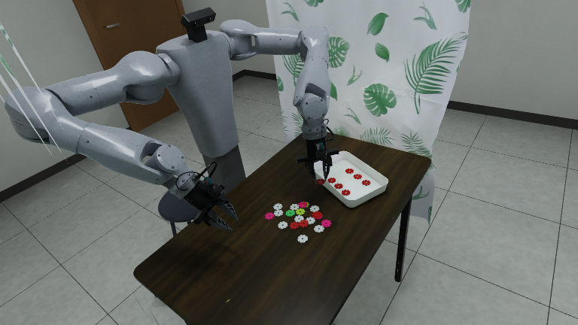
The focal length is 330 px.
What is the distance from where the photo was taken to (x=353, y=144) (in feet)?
4.689

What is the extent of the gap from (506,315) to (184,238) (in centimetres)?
146.2

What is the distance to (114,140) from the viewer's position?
0.798m

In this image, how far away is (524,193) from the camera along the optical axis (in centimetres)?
208.0

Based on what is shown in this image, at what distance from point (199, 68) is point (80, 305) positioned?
1.578 m

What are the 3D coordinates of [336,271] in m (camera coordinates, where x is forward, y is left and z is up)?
(0.914, -0.132, -0.304)

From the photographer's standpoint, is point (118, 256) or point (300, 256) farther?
point (118, 256)

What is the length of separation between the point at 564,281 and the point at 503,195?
24.95 inches

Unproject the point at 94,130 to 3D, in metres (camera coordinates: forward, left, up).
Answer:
(0.790, 0.471, 0.077)

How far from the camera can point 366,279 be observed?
171.4 cm

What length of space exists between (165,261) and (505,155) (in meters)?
2.461

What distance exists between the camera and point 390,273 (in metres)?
1.726

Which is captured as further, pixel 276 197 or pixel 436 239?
pixel 436 239

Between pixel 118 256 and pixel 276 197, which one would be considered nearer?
pixel 276 197

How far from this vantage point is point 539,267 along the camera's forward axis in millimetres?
1652

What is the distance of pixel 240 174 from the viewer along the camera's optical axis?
1358 millimetres

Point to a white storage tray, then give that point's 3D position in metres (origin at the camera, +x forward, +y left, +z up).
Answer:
(358, 192), at (1.168, -0.249, -0.106)

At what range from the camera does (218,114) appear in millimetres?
1151
